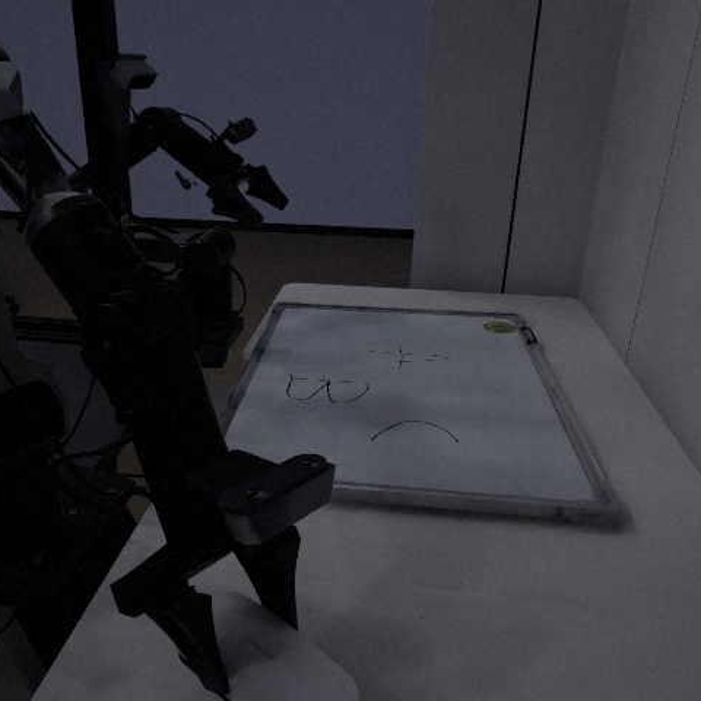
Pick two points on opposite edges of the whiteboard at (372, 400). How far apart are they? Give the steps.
Actual size ~ 44.5 cm
Edge pixels: (233, 387), (575, 419)
Size in the image = sqrt((575 - 233)**2 + (419 - 387)**2) = 343 px
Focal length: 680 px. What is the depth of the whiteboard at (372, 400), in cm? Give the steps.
Depth = focal length * actual size / size in the image = 680 * 44.5 / 343 = 88.2 cm
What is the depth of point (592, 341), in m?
1.147
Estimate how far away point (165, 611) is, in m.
0.405
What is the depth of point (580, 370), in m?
1.038
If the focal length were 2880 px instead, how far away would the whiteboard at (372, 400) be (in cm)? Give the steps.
Depth = focal length * actual size / size in the image = 2880 * 44.5 / 343 = 373.6 cm
